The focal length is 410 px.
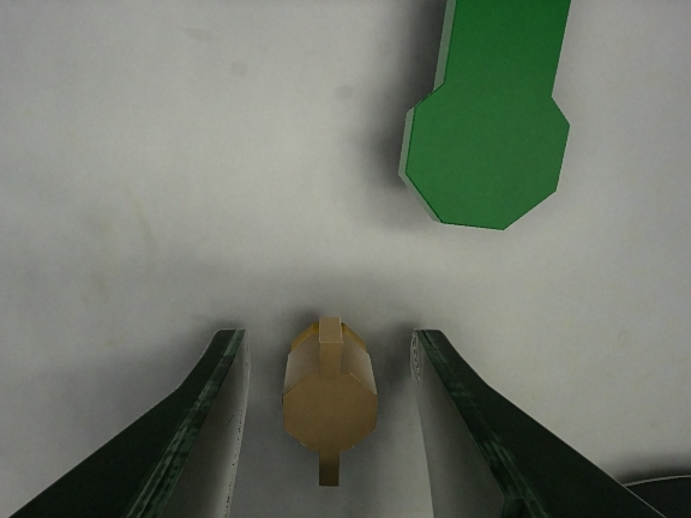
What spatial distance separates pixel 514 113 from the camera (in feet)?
0.253

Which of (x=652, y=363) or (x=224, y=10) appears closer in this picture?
(x=224, y=10)

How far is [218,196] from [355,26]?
52 millimetres

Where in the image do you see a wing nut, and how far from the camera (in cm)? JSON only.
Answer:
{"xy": [341, 402], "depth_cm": 9.5}

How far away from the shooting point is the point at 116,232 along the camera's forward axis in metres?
0.106

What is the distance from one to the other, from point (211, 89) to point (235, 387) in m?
0.071

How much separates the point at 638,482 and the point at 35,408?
19.1 cm

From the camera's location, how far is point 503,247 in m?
0.114

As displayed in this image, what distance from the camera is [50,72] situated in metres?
0.094

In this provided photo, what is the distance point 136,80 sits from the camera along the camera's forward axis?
0.313ft

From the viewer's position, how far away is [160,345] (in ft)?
0.386

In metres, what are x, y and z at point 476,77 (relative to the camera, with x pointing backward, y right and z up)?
(-0.075, 0.023, 0.033)

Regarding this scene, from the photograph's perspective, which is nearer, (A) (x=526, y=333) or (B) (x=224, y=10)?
(B) (x=224, y=10)

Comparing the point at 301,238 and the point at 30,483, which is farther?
the point at 30,483

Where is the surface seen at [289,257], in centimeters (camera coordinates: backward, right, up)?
(-11.1, -1.5, 0.1)

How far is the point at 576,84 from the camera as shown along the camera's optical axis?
0.334ft

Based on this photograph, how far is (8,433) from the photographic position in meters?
0.124

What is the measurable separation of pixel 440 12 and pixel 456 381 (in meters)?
0.082

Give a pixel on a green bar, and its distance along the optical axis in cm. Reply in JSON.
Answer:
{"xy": [514, 133], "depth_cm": 7.8}
